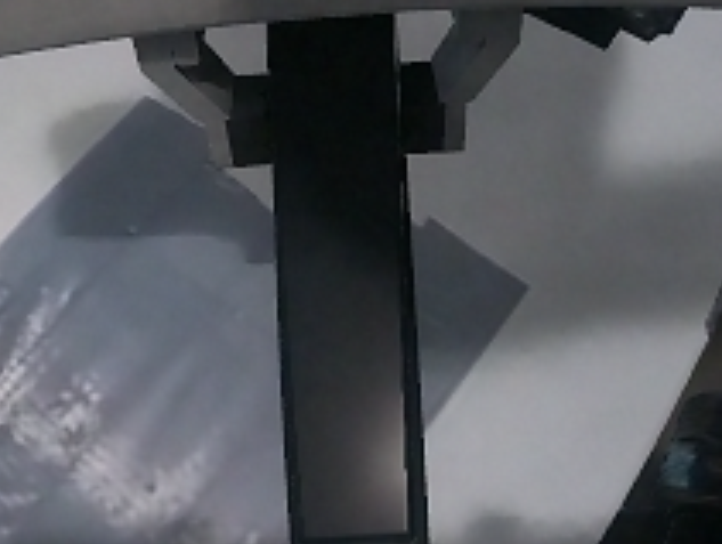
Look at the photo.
**Are the camera and the spot at (419, 193) separated by more than 200 mm? Return a boolean.**
true

**Where along the depth axis is the black stapler at (337, 378), counting from the camera? In millimeters, please.**
160 mm

**Give the depth of the spot at (343, 261) relative to the camera. In millimeters, please.**
166 mm

**Depth ordering question: the spot at (593, 330) in front of the spot at (18, 73) relative to the camera? Return a boolean.**
true

